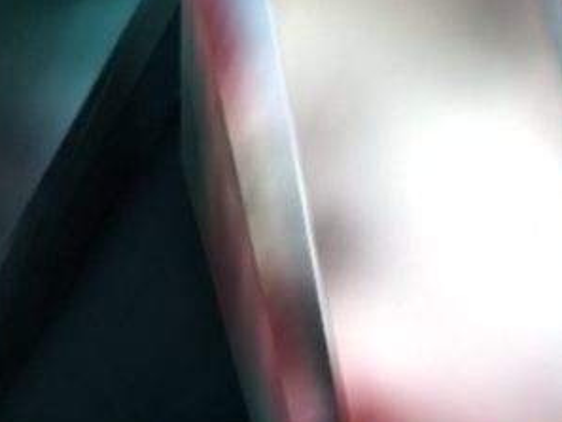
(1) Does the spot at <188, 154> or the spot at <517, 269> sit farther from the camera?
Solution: spot at <188, 154>
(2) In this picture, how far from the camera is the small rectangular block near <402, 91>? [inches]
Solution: 11.2
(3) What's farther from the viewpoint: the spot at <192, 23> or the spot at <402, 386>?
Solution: spot at <192, 23>
